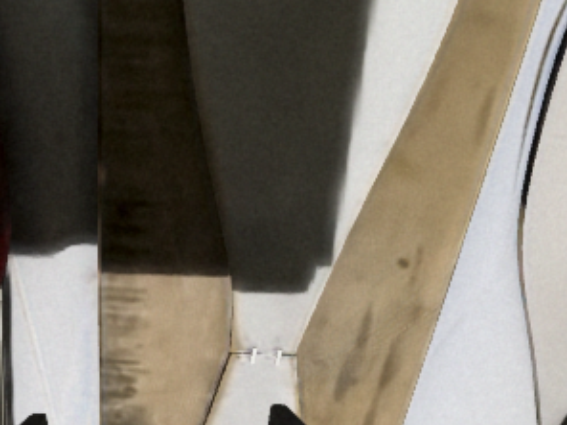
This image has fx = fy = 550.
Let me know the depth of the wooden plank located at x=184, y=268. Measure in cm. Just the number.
15.5
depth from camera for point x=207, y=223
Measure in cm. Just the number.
15.1
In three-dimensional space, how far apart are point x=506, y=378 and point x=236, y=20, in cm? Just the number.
15.0
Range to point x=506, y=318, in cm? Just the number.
19.2
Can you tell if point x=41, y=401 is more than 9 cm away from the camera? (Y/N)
Y
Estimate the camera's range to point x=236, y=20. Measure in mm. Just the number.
129
